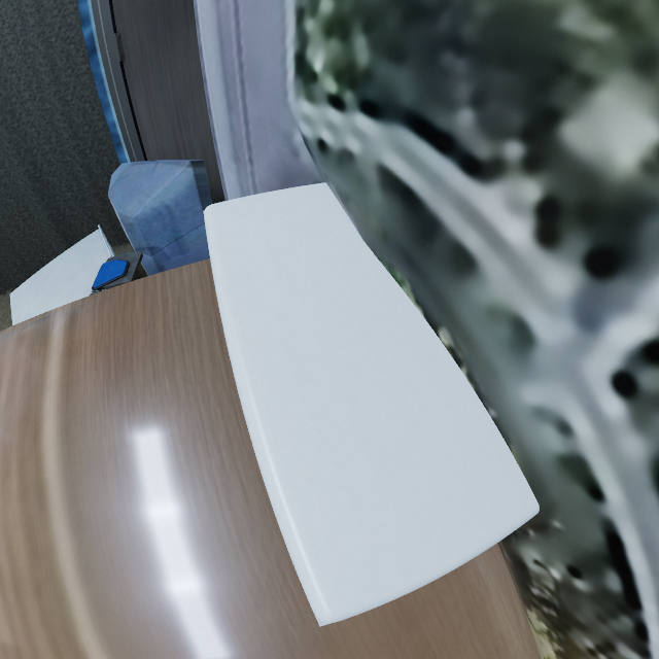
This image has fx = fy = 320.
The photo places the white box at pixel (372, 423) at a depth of 75 mm.
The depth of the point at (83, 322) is 133 mm.
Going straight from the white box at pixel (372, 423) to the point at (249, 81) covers 156 mm.
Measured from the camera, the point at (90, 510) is 89 mm away.
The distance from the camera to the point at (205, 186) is 1010 mm.
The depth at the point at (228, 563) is 88 mm.
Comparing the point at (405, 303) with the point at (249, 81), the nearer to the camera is the point at (405, 303).
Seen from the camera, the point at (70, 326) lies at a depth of 131 mm.
